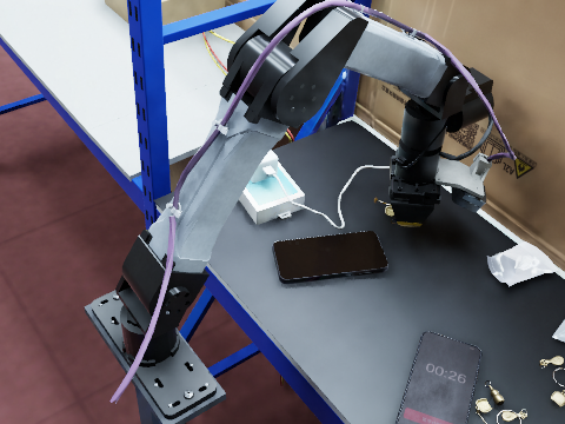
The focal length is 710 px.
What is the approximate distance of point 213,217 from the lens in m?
0.755

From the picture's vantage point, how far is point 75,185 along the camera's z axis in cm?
221.5

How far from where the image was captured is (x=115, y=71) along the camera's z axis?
134.6cm

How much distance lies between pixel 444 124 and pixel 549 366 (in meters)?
0.329

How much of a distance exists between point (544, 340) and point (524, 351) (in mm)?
35

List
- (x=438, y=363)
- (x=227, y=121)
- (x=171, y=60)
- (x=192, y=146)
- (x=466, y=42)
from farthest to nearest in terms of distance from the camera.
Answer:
(x=171, y=60) > (x=192, y=146) > (x=466, y=42) > (x=438, y=363) > (x=227, y=121)

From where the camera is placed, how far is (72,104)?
1264mm

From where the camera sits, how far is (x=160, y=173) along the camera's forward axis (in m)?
1.051

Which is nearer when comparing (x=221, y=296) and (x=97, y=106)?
(x=221, y=296)

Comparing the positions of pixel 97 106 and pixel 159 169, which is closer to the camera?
pixel 159 169

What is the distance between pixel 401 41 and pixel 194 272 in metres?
0.336

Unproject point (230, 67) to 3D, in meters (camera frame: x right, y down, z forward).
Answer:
(-0.054, -0.147, 0.726)

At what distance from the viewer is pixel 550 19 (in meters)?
0.874

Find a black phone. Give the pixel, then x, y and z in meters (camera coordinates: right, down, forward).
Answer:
(445, 363), at (0.199, 0.185, 0.869)

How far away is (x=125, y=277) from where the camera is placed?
80.1 centimetres

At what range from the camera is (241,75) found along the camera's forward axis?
2.342 feet

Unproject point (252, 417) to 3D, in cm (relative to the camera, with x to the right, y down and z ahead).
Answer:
(-7.0, 47.8, 165.2)

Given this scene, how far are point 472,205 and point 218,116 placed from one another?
0.417 m
